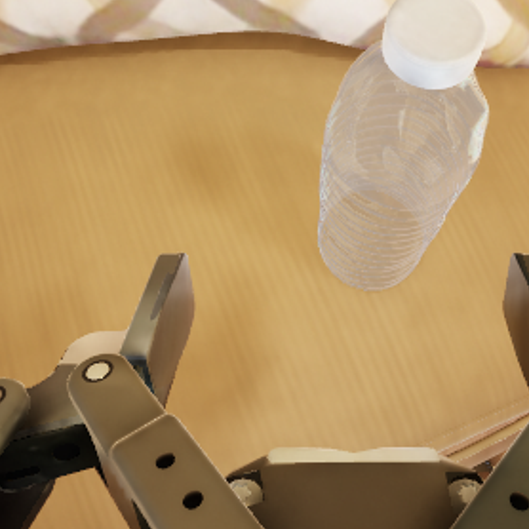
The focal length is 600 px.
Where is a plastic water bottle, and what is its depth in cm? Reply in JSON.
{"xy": [372, 134], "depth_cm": 19.7}
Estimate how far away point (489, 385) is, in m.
0.331
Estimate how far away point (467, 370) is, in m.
0.330
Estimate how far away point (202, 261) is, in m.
0.337
